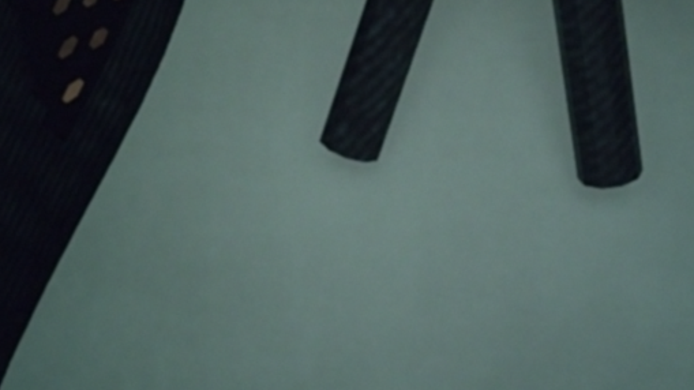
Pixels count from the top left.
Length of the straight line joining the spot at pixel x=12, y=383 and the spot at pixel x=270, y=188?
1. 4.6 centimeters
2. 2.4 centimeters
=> 2. 2.4 centimeters
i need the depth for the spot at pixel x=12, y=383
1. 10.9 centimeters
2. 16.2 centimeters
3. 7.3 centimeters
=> 1. 10.9 centimeters
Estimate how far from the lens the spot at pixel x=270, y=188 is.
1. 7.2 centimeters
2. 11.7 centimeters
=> 2. 11.7 centimeters
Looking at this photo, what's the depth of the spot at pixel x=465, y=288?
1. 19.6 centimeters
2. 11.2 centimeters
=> 2. 11.2 centimeters
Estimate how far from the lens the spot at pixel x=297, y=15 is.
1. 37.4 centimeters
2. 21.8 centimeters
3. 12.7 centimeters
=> 3. 12.7 centimeters
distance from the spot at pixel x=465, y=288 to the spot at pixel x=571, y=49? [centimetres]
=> 2.0 centimeters
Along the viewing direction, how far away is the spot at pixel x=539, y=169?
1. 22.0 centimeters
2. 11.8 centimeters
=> 2. 11.8 centimeters
